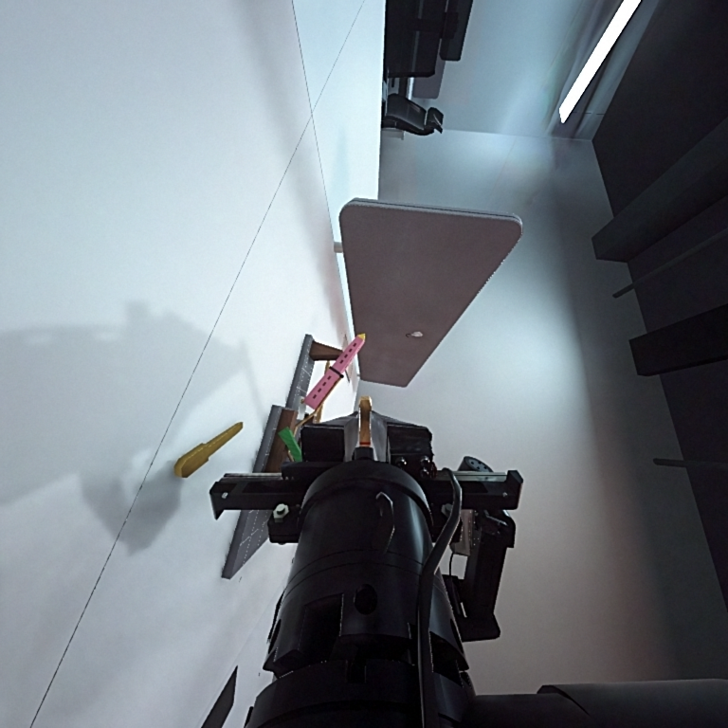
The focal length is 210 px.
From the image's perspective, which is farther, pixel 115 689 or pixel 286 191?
pixel 286 191

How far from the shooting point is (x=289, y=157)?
0.773 ft

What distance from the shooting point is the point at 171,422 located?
5.74 inches

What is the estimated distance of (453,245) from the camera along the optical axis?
0.396 meters

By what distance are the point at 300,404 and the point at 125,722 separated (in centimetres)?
27.6

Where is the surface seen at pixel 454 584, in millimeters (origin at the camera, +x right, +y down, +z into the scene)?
(214, 521, 498)

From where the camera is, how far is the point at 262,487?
0.122m

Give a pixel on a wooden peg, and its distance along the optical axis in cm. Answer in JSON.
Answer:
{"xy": [201, 459], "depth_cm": 16.9}

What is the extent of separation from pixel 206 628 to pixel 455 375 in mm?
1879

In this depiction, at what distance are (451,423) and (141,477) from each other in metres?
1.827

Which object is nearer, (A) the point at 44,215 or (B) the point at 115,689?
(A) the point at 44,215

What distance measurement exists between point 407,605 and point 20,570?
16.2 centimetres

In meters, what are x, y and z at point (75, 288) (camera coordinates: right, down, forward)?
(-0.126, -0.033, 0.092)

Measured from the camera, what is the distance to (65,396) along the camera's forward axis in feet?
0.309

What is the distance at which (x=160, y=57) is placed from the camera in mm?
108

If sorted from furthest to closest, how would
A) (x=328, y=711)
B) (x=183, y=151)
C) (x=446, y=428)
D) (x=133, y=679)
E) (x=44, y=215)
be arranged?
(x=446, y=428) > (x=133, y=679) > (x=183, y=151) > (x=44, y=215) > (x=328, y=711)

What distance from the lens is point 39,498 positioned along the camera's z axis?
91mm

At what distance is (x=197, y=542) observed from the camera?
18.9cm
